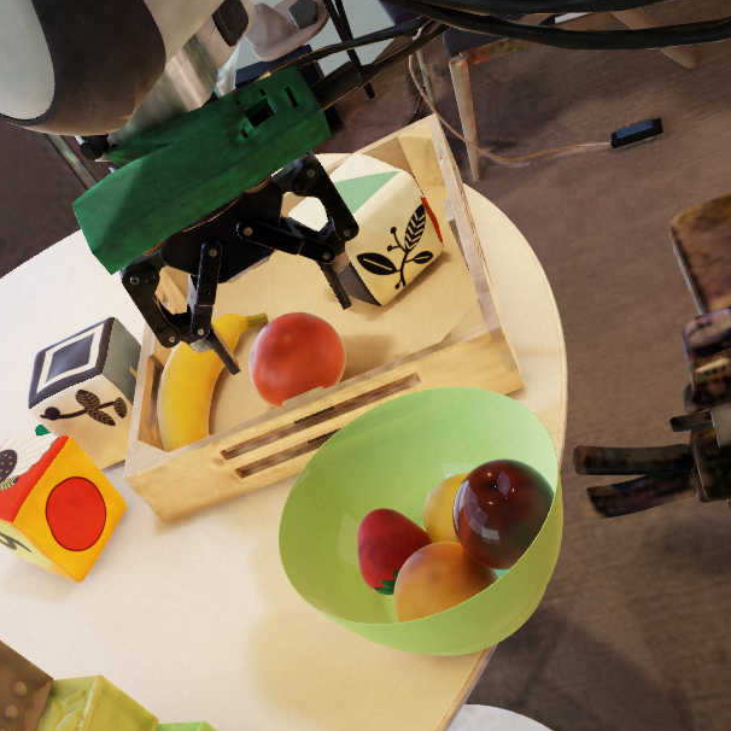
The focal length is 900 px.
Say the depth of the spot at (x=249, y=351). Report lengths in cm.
76.4 cm
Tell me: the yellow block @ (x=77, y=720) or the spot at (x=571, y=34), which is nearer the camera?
the spot at (x=571, y=34)
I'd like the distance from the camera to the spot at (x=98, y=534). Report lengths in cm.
66.3 cm
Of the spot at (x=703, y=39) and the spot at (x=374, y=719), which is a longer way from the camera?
the spot at (x=374, y=719)
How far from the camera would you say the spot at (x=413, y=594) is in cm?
45.1 cm
